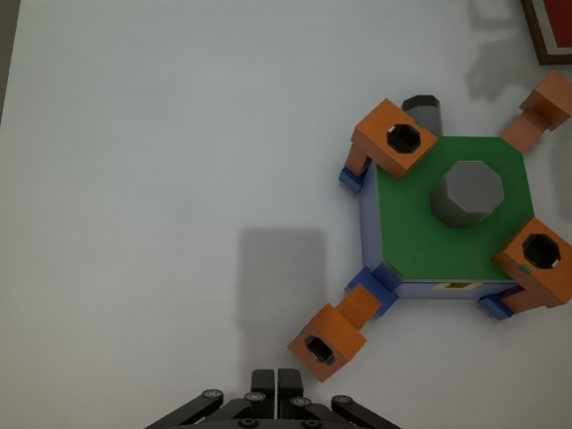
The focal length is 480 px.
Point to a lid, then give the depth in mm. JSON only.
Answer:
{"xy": [450, 222], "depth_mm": 212}

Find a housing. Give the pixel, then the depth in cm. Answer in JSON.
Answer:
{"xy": [562, 273], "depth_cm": 19.7}

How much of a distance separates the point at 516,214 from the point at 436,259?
0.145ft

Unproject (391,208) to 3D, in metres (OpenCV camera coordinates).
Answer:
(0.048, -0.003, 0.218)

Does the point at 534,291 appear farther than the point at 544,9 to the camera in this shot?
No

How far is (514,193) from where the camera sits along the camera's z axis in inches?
8.80

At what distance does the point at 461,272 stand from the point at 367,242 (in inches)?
1.96

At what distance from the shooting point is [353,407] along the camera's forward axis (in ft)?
0.456

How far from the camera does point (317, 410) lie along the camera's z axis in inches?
5.36

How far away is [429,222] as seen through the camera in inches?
8.52

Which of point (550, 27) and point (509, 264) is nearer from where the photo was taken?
point (509, 264)

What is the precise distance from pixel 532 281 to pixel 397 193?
66 mm

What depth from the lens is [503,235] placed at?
8.50 inches

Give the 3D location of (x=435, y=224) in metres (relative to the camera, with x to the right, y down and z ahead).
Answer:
(0.067, 0.005, 0.216)

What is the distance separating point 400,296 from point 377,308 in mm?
19

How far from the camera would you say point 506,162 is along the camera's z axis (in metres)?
0.229

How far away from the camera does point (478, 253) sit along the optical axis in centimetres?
21.3

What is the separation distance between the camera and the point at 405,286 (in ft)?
0.723

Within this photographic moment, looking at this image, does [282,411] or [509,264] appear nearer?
[282,411]
